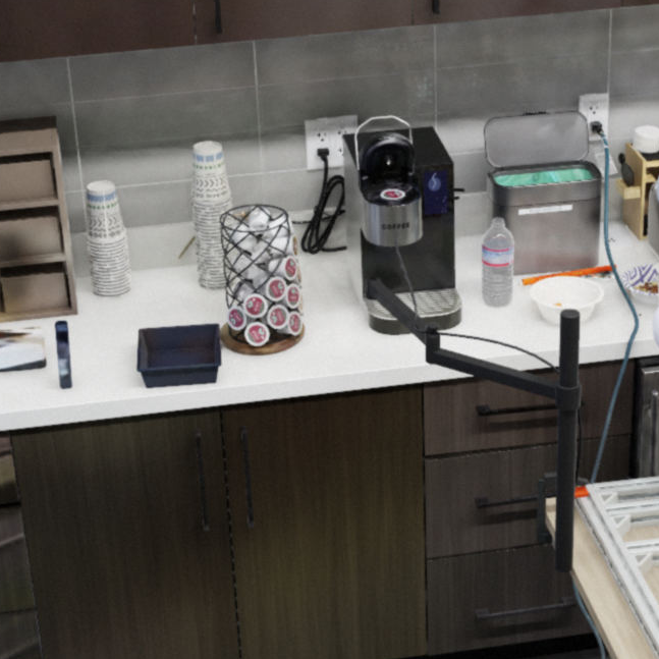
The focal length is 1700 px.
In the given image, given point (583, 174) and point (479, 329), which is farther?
point (583, 174)

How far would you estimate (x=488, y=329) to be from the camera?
139.93 inches

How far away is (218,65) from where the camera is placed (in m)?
3.724

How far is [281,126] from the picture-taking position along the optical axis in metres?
3.810

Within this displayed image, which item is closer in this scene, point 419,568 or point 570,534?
point 570,534

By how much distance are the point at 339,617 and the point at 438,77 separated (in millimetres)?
1221

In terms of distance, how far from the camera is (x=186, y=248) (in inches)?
152.44

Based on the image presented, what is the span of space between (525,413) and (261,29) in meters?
0.956

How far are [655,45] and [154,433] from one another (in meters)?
1.464

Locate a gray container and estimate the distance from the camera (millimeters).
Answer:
(566,208), 3722 millimeters

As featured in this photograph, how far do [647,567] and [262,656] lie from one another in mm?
1080

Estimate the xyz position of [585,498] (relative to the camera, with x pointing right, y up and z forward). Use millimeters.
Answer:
(467, -309, 3098)

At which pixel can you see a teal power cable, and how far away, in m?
[602, 152], 3.867 m

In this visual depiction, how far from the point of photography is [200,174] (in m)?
3.665

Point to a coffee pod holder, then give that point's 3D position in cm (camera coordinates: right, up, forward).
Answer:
[255, 316], at (-15.1, 2.7, 344.6)

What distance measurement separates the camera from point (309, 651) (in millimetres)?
3712

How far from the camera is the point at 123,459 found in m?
3.426

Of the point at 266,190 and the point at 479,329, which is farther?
the point at 266,190

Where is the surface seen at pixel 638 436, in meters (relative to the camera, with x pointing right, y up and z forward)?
(0.647, -0.224, 3.558)

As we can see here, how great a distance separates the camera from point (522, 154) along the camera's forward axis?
3786 mm
